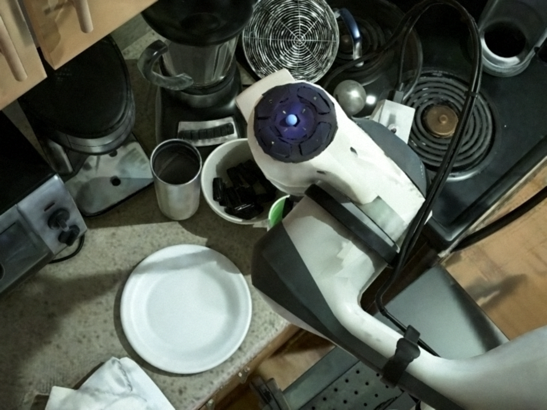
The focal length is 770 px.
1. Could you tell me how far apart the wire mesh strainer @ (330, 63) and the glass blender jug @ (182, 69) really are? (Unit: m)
about 0.23 meters
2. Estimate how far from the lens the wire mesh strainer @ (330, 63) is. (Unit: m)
about 1.22 meters
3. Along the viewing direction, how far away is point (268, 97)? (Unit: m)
about 0.64 meters
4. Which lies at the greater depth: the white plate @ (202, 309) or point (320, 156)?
the white plate @ (202, 309)
